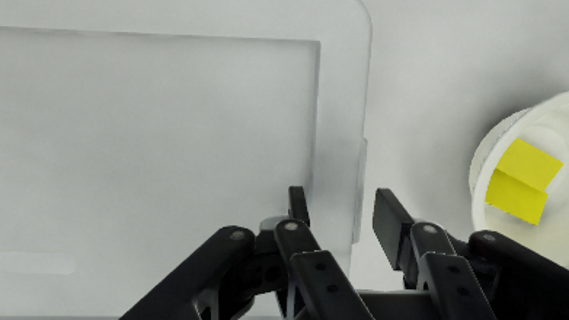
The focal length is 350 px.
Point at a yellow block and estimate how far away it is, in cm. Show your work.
Pixel: (517, 160)
Endpoints: (521, 181), (538, 149)
Size in pixels = √((538 - 521)² + (181 - 149)²) = 36 px
Actual size ≈ 2.9 cm
Distance = focal length · actual size / size in pixels = 350 · 2.9 / 36 = 28.2 cm
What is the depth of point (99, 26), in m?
0.15
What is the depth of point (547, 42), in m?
0.28
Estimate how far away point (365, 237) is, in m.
0.32
